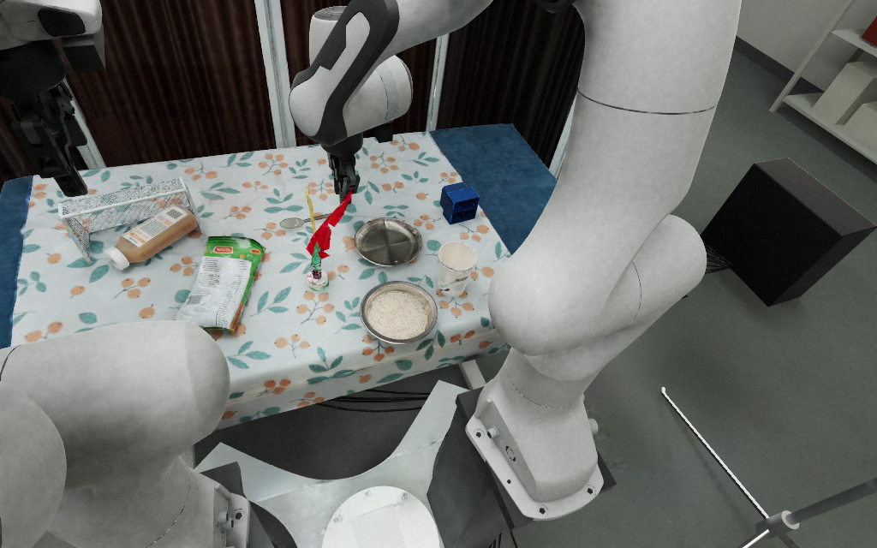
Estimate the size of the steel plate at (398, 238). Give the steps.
Real size ≈ 13.9 cm
Edge pixels: (353, 242), (422, 242)
Size in the image = 422 - 353 = 69 px
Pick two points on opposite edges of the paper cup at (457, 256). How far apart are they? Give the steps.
Real size ≈ 7.1 cm
Edge pixels: (438, 256), (477, 256)
Size in the image = 477 - 438 = 39 px
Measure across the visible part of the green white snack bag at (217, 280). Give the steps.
Real size ≈ 10.0 cm
Edge pixels: (198, 273), (248, 293)
Size in the image = sqrt((248 - 198)^2 + (293 - 273)^2) = 54 px
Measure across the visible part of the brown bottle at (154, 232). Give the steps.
Real size ≈ 5.8 cm
Edge pixels: (147, 220), (164, 248)
Size in the image = sqrt((164 - 147)^2 + (248 - 220)^2) = 33 px
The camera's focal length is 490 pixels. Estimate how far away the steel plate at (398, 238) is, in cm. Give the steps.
Distance from the camera = focal length * real size / size in the image = 490 * 13.9 / 69 = 98.7 cm
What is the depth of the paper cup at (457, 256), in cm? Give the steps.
Distance from the camera = focal length * real size / size in the image = 490 * 7.1 / 39 = 89.2 cm
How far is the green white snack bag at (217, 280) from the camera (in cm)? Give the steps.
Distance from the camera = focal length * real size / size in the image = 490 * 10.0 / 54 = 90.7 cm
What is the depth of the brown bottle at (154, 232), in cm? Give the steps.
Distance from the camera = focal length * real size / size in the image = 490 * 5.8 / 33 = 86.1 cm
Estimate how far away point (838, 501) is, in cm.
100.5
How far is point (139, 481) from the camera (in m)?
0.373
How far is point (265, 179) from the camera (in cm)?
108.2
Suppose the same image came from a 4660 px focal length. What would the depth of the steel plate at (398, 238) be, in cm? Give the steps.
Distance from the camera = focal length * real size / size in the image = 4660 * 13.9 / 69 = 938.8 cm
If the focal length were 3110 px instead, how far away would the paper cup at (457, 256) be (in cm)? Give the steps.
Distance from the camera = focal length * real size / size in the image = 3110 * 7.1 / 39 = 566.2 cm
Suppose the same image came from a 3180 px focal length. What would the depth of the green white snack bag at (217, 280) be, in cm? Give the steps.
Distance from the camera = focal length * real size / size in the image = 3180 * 10.0 / 54 = 588.9 cm
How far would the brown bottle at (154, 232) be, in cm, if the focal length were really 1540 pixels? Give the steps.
Distance from the camera = focal length * real size / size in the image = 1540 * 5.8 / 33 = 270.7 cm
